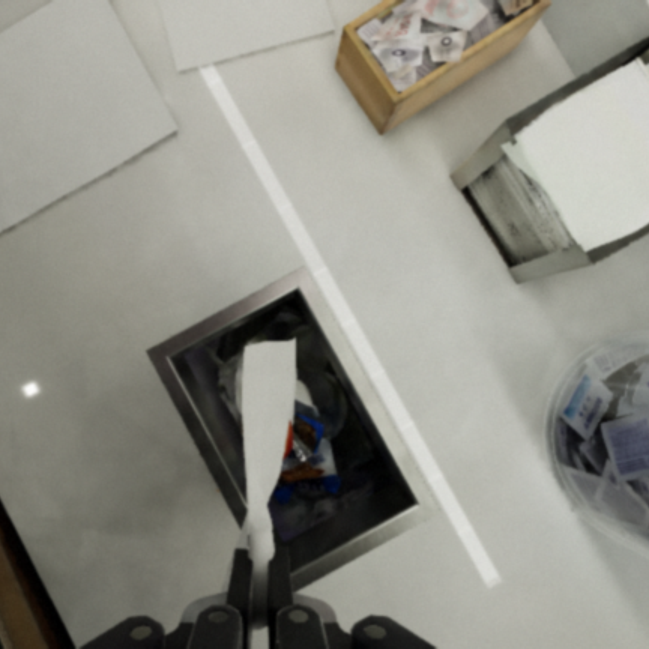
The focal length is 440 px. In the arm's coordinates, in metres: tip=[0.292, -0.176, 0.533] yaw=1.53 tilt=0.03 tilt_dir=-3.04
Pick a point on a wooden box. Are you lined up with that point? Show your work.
Wooden box: pixel (412, 84)
Spot straight below the gripper: (268, 406)
Gap right in the image: about 0.139 m
Gap up in the image: about 0.330 m
Image right, in the arm's axes = (cos(yaw), sin(yaw)) = (cos(1.53), sin(1.53)) = (0.041, 0.999)
Image up, in the arm's axes = (-sin(yaw), cos(yaw)) = (-0.999, 0.041)
Move = gap right * image right + gap up * image up = 0.139 * (0.041, 0.999) + 0.330 * (-0.999, 0.041) = (-0.324, 0.152) m
Target = tip + move = (0.292, -0.176) + (-0.324, 0.152) = (-0.032, -0.024) m
Distance to move = sqrt((-0.324)^2 + 0.152^2) = 0.358 m
Lined up (within 0.02 m)? 0.358 >= 0.02, so no
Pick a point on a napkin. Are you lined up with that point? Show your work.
Napkin: pixel (576, 158)
Spot straight below the gripper: (268, 406)
Gap right in the image: about 0.254 m
Gap up in the image: about 0.236 m
Image right, in the arm's axes = (cos(yaw), sin(yaw)) = (cos(1.53), sin(1.53)) = (0.041, 0.999)
Image up, in the arm's axes = (-sin(yaw), cos(yaw)) = (-0.999, 0.041)
Move = gap right * image right + gap up * image up = 0.254 * (0.041, 0.999) + 0.236 * (-0.999, 0.041) = (-0.225, 0.263) m
Target = tip + move = (0.292, -0.176) + (-0.225, 0.263) = (0.067, 0.087) m
Distance to move = sqrt((-0.225)^2 + 0.263^2) = 0.346 m
Lined up (within 0.02 m)? 0.346 >= 0.02, so no
